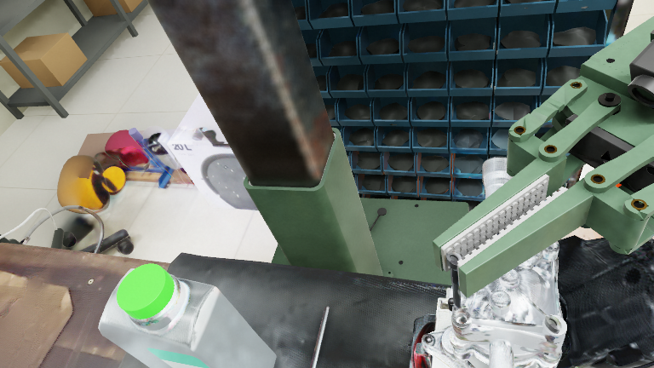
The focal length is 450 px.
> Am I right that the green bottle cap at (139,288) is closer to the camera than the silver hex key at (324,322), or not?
Yes
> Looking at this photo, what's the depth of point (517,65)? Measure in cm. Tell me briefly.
Close to 112.2 centimetres.
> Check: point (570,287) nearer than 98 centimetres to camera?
Yes
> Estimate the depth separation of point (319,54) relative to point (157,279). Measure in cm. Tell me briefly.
About 80.7 centimetres further away.
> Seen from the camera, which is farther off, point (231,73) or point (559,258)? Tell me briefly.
Looks like point (231,73).
